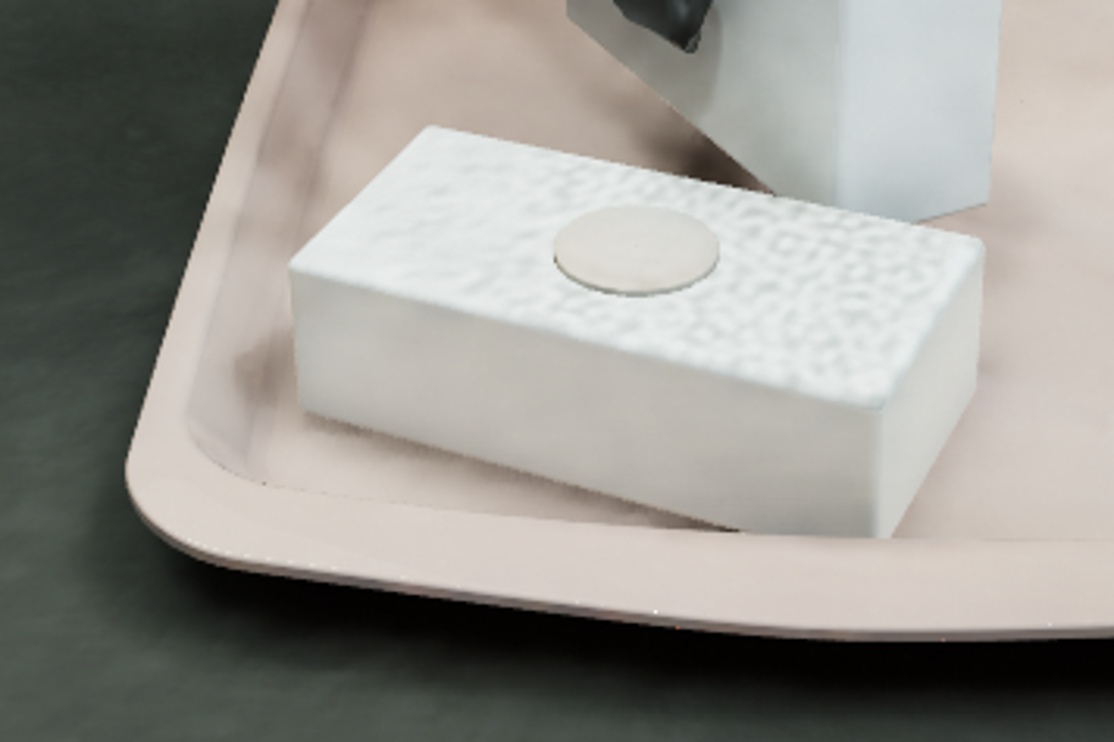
Operator: how long the white rectangular block at (464, 280) is (inches)? No need to be exact. Number only.
Robot: 3
